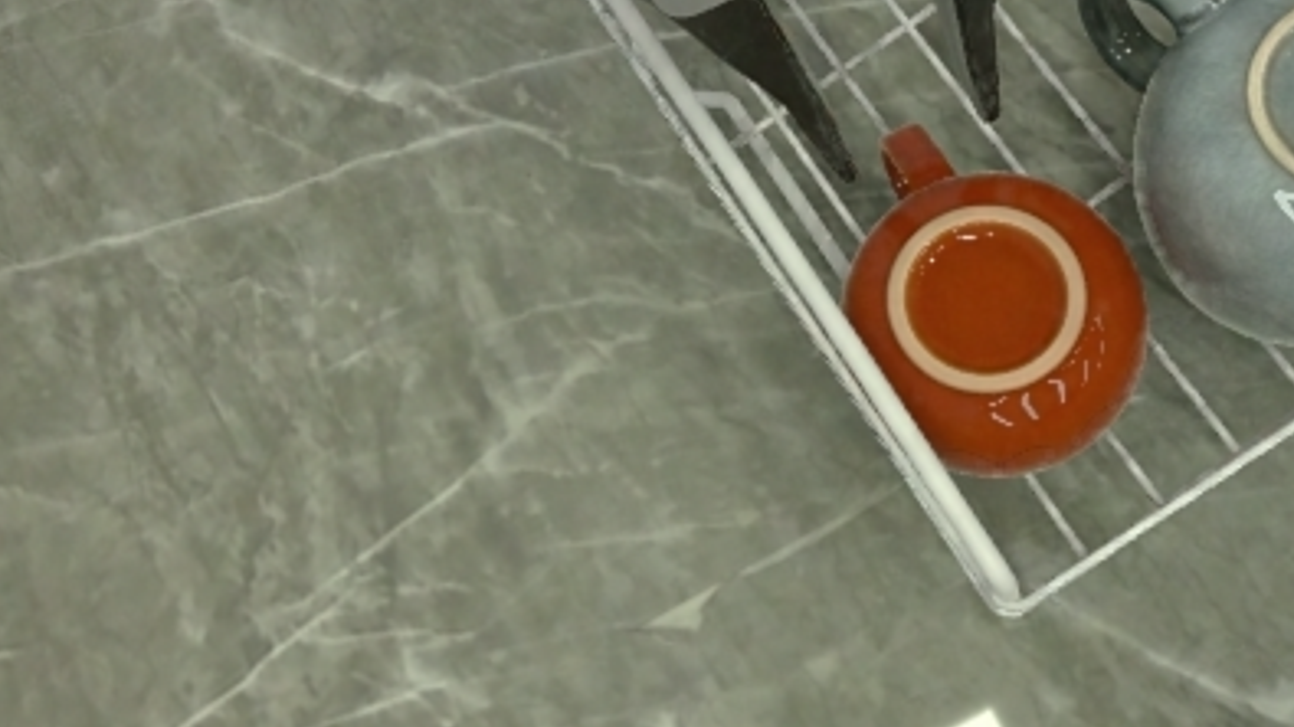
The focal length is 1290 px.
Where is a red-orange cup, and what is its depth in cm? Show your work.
Location: (961, 266)
Edge pixels: (852, 261), (1136, 386)
Size in pixels = √((1136 - 852)² + (386 - 261)²) = 310 px
True size ≈ 8.1 cm
Depth = focal length × true size / size in pixels = 1290 × 8.1 / 310 = 33.7 cm
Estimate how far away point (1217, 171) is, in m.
0.307
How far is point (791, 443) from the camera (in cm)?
43.7
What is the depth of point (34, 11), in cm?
54.1
